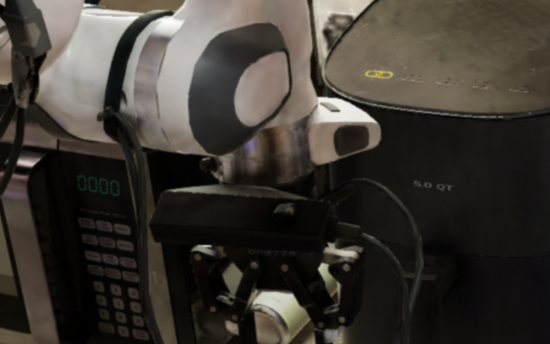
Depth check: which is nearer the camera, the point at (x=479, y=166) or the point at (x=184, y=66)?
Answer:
The point at (x=184, y=66).
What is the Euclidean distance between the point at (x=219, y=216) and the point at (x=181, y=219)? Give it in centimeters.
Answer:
3 centimeters.
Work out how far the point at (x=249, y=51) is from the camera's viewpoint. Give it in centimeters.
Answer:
117 centimeters.
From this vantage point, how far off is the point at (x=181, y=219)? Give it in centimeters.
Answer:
125 centimeters.
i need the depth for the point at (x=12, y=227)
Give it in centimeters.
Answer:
151 centimeters.
